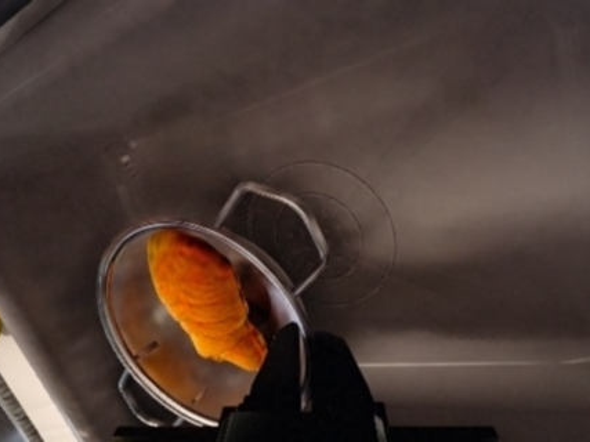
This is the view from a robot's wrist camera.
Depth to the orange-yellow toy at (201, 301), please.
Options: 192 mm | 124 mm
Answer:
124 mm
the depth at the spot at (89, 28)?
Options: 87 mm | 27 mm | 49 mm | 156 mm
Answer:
87 mm
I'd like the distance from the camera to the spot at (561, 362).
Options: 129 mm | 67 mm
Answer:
129 mm
